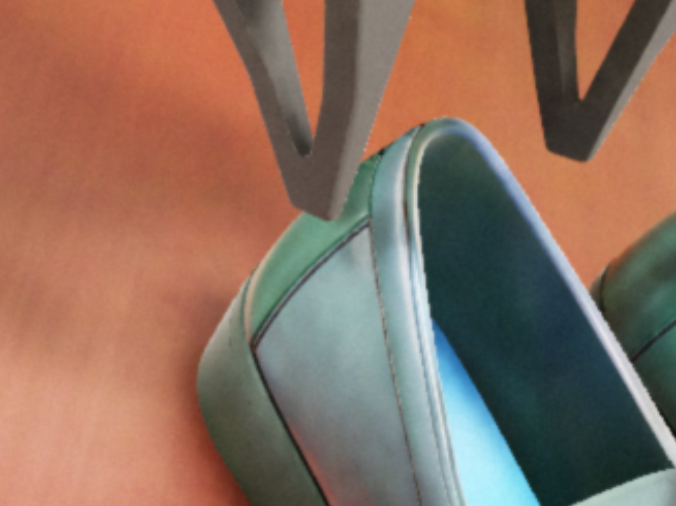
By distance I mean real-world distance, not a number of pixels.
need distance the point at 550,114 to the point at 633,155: 8.6in
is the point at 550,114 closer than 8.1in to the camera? no
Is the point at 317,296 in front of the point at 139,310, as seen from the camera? yes
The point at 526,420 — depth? 15.6in
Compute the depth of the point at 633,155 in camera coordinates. 23.4in
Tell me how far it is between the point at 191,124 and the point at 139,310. 3.6in
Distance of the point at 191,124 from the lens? 19.0in
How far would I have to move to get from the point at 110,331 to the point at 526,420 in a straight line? 4.8in
